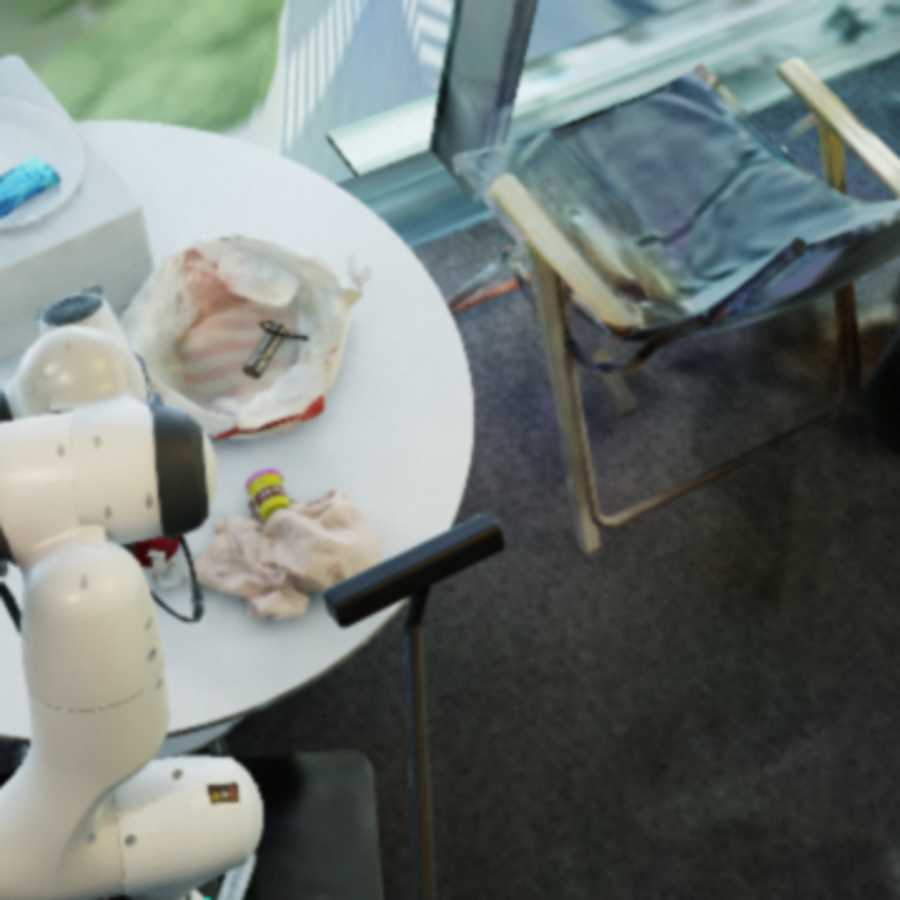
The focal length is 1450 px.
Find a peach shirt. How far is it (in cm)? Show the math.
Location: (287, 562)
Opposite edges: (219, 591), (352, 505)
Size in the image = √((352 - 219)² + (591 - 505)²) = 158 px
Physical size ≈ 19.8 cm
Distance from the camera = focal length × physical size / size in the image = 1450 × 19.8 / 158 = 181.7 cm
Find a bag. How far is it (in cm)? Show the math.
Location: (216, 302)
Opposite edges: (138, 294), (340, 365)
Size in the image = √((340 - 138)² + (365 - 294)²) = 214 px
Physical size ≈ 29.0 cm
Distance from the camera = focal length × physical size / size in the image = 1450 × 29.0 / 214 = 196.5 cm
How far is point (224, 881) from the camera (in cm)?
163.5
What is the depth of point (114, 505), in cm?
112.3
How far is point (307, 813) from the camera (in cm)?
172.3
